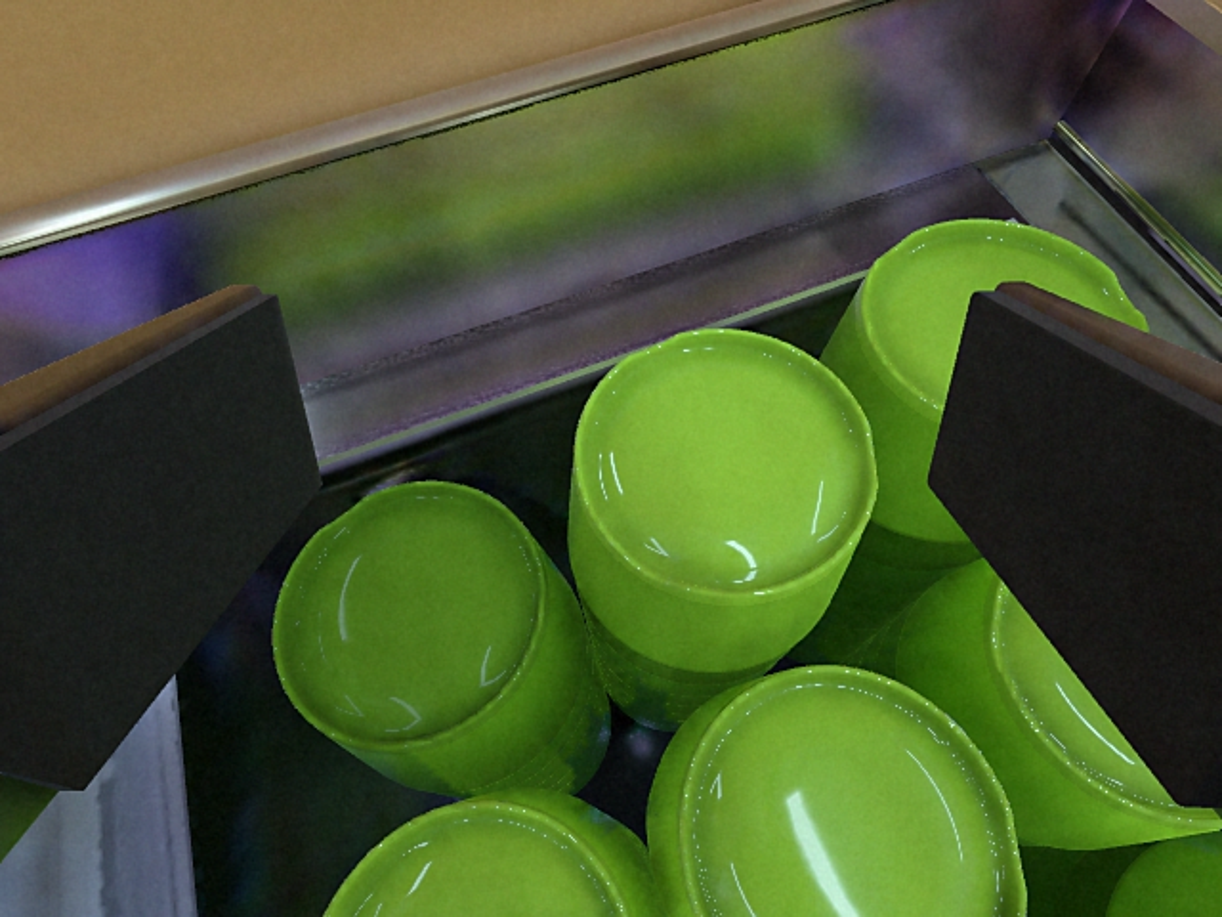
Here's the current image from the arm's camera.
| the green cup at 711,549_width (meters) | 0.089 |
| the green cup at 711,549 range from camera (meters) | 0.199 |
